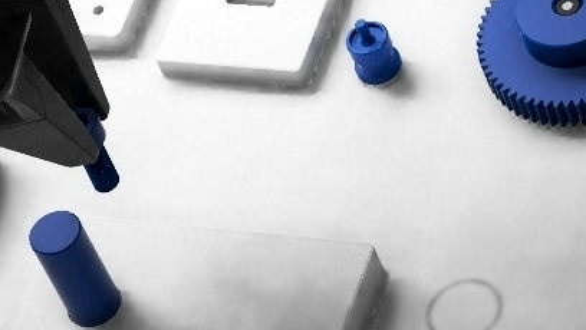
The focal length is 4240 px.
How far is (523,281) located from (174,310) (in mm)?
103

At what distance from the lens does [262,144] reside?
1.299 meters

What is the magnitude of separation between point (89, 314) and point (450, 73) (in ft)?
0.448

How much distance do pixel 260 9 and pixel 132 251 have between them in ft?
0.326

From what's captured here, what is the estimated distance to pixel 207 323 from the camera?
4.079 ft

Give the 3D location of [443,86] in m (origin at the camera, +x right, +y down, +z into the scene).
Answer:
(0.046, -0.024, 1.292)

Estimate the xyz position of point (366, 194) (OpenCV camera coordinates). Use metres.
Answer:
(0.022, 0.009, 1.274)

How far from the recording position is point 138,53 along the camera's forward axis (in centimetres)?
133.7

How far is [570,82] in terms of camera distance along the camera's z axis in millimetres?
1264

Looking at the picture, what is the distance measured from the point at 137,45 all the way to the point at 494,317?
0.568 ft

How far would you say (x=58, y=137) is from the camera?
121.0 centimetres

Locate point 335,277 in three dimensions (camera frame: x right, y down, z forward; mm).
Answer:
(12, 33, 1240)

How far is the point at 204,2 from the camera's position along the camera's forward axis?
1.331 m

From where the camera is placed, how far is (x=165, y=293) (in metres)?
1.255

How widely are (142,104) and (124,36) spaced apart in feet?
0.085

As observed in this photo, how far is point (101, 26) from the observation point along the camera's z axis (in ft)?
4.388

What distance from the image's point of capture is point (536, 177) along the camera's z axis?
125.9cm
